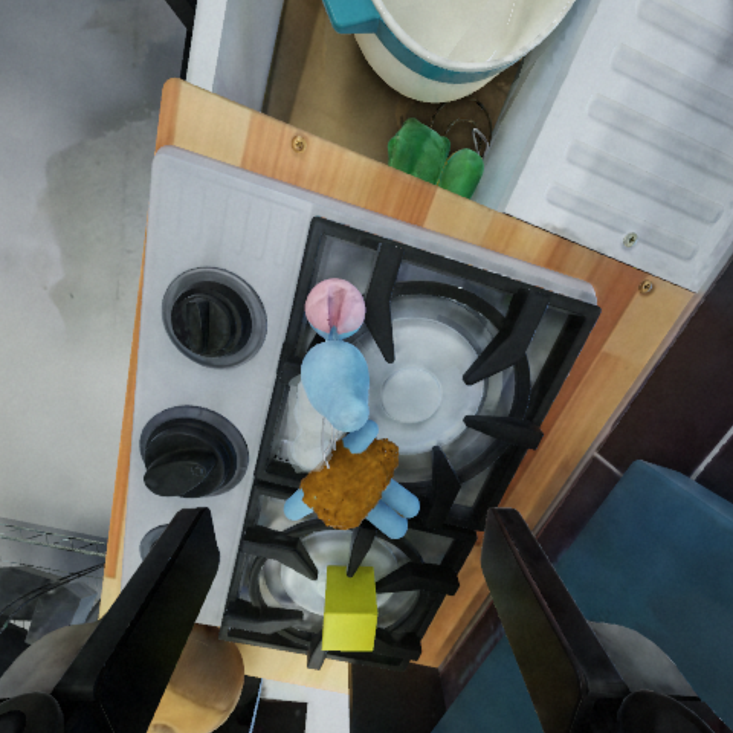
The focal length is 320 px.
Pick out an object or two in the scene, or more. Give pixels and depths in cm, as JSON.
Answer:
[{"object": "plush toy", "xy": [342, 490], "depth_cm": 13.7}, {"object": "yellow cube", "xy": [341, 611], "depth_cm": 17.4}, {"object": "stove knob", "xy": [188, 457], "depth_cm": 15.9}]

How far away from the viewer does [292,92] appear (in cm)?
20.4

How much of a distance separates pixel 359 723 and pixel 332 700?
1.48 metres

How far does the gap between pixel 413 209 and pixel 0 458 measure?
1.27m

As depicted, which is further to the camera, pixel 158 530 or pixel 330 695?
pixel 330 695

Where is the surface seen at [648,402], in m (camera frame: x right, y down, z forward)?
(0.155, 0.020, 0.180)

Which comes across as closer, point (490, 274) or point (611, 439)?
point (490, 274)

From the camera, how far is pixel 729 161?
6.04 inches

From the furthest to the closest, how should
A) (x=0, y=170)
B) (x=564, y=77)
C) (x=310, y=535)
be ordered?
(x=0, y=170)
(x=310, y=535)
(x=564, y=77)

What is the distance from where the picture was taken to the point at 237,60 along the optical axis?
0.523ft

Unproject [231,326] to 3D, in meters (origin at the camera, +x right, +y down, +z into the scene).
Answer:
(-0.061, -0.018, 0.142)

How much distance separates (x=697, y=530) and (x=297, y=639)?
0.23 meters

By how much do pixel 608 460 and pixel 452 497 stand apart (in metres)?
0.10

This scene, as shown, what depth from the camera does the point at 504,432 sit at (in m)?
0.16

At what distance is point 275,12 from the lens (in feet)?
0.60

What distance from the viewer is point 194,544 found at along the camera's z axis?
7.6cm

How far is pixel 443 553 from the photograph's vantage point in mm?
214

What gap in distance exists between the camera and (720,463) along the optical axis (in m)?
0.14
